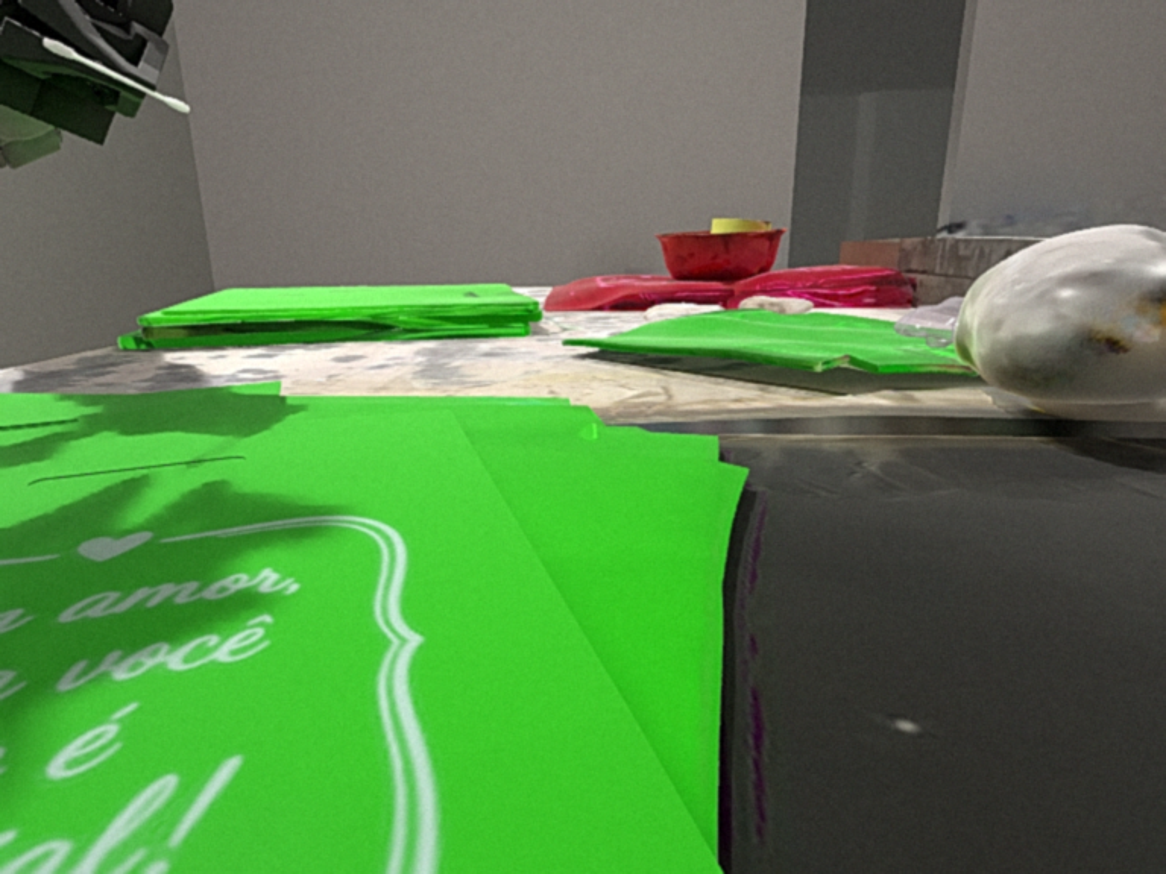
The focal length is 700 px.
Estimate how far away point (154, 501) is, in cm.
28.0
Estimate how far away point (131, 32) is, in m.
0.390
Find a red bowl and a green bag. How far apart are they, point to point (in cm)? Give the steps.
Red bowl: at (750, 255), depth ~ 111.9 cm
Green bag: at (817, 331), depth ~ 63.0 cm
Gap across the image ~ 20.2 cm
Depth gap = 111.9 - 63.0 = 48.9 cm
Straight-line distance = sqrt(gap across the image**2 + depth gap**2) = sqrt(20.2**2 + 48.9**2) = 52.9 cm
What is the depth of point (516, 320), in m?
0.824
